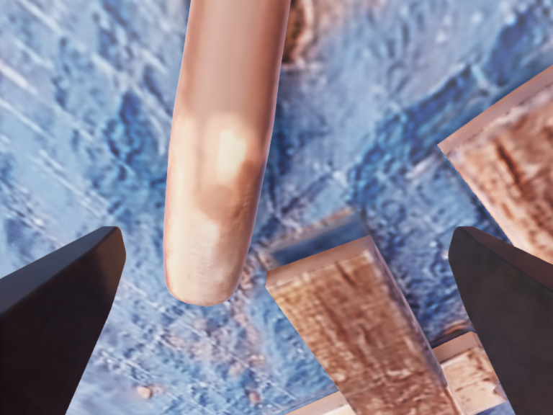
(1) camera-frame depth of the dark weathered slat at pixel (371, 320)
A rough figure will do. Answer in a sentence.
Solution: The depth is 0.17 m.
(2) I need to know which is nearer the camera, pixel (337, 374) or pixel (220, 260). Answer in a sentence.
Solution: It looks like pixel (220, 260) is nearer.
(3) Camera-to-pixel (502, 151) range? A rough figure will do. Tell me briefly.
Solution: 0.14 m.
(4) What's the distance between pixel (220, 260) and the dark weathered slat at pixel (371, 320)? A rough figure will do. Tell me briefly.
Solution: approx 0.07 m
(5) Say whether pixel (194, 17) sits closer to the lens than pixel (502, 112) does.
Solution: yes
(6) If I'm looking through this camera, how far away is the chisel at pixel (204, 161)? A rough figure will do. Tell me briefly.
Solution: About 0.12 m.
